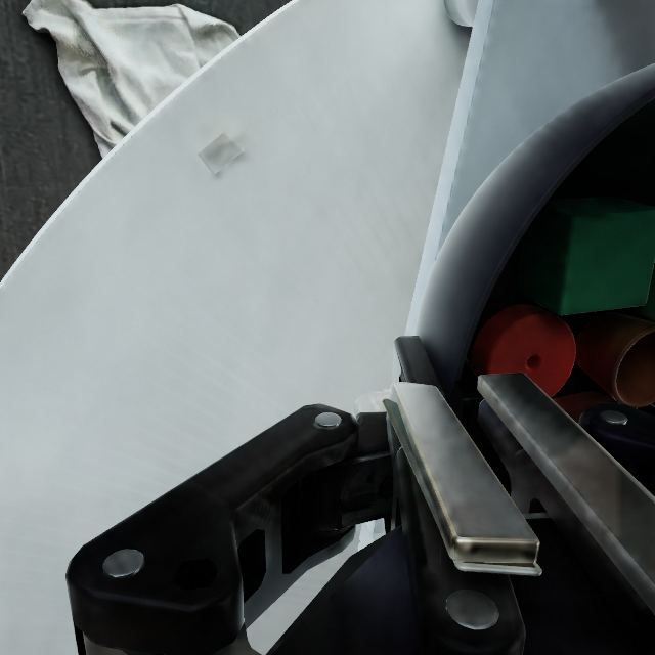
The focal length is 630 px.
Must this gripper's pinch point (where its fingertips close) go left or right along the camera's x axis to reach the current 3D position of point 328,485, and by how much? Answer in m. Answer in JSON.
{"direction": "left", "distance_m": 0.025}

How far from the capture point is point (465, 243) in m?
0.150

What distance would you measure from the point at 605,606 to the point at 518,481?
0.093ft

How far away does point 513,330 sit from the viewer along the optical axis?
206 mm

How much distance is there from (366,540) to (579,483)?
17.6 cm

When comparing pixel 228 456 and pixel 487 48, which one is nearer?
pixel 228 456

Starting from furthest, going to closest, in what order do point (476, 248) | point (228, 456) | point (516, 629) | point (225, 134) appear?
1. point (225, 134)
2. point (476, 248)
3. point (228, 456)
4. point (516, 629)

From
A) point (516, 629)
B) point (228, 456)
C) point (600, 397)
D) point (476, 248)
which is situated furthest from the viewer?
point (600, 397)

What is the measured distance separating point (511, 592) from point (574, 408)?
0.158m

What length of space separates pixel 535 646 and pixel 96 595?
0.054 metres

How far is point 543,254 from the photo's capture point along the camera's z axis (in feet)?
0.648

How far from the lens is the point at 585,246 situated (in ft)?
0.615

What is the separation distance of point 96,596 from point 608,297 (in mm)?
171

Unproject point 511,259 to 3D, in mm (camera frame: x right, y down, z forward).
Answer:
(61, -23, 210)

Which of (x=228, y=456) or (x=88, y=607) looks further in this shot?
(x=228, y=456)

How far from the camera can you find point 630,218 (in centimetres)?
18.9

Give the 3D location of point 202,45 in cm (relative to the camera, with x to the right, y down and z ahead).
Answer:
(-17.8, -39.9, 89.6)

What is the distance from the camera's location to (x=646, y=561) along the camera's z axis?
0.245ft

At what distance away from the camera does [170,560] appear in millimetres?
84

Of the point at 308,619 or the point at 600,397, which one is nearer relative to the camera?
the point at 308,619

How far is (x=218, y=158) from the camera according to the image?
0.252 metres

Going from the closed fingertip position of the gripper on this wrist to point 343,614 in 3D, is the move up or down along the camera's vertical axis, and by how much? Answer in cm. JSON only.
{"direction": "down", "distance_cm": 2.5}

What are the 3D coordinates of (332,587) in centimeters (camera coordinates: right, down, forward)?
(0.1, 3.5, 8.5)

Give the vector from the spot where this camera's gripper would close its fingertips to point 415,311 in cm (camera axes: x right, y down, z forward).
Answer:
(0.6, -1.7, 5.3)

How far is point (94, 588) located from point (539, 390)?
0.080 metres

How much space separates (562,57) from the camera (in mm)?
203

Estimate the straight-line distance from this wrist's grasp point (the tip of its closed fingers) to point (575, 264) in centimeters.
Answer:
5.9
